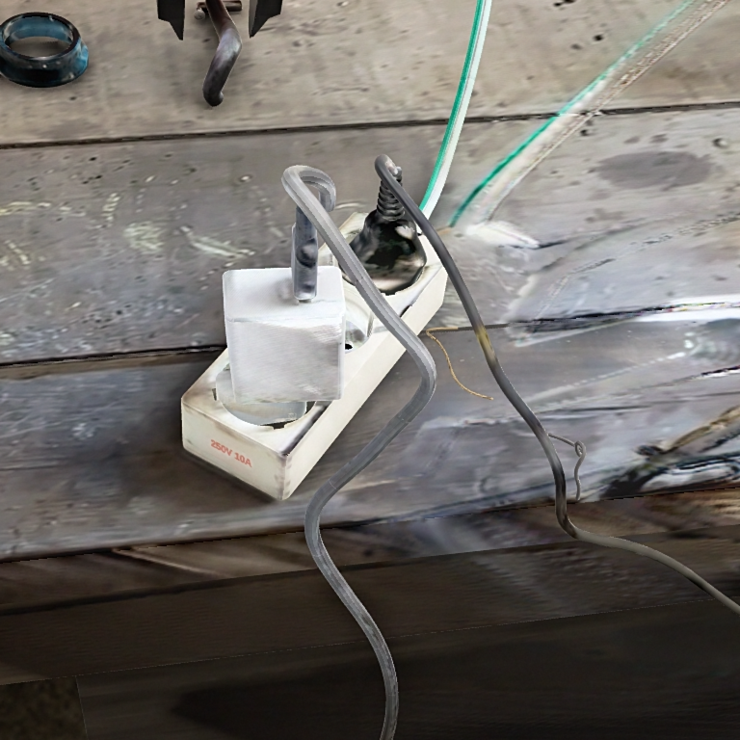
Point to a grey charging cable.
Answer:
[334, 241]

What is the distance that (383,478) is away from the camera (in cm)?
50.7

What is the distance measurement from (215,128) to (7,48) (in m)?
0.111

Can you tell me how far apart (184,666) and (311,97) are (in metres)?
0.287

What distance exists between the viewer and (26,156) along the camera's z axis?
2.018 feet

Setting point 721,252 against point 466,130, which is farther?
point 466,130

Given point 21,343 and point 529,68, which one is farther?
point 529,68

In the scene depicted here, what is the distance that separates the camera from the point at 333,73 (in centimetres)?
67.4

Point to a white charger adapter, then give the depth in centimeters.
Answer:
[294,359], 46.7 centimeters

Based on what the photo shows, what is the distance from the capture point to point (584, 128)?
66.0 cm

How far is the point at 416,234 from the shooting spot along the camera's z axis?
0.532m

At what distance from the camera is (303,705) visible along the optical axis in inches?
24.22

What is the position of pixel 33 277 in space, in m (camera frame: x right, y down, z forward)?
(-0.146, -0.040, 0.565)

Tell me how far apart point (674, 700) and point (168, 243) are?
36.5cm

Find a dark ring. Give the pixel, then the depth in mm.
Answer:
[39, 69], 643 mm

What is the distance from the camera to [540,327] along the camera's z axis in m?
0.568

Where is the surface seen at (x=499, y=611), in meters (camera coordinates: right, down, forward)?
(0.056, 0.105, 0.566)

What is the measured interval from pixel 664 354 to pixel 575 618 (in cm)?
13.2

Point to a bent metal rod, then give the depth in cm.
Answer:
[224,27], 66.3 cm

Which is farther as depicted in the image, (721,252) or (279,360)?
(721,252)

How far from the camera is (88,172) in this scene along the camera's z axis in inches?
24.06
